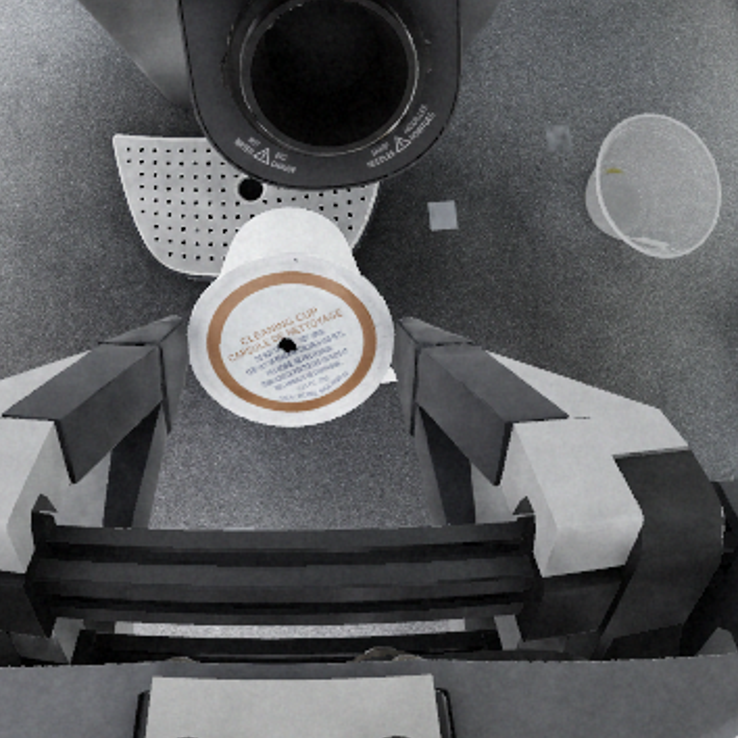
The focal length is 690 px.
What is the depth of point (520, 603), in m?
0.089
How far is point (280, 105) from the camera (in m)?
0.227
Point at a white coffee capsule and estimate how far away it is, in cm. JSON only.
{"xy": [259, 355], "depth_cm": 17.1}
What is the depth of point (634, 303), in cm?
48.7
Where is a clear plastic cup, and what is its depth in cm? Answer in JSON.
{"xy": [663, 167], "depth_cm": 45.3}
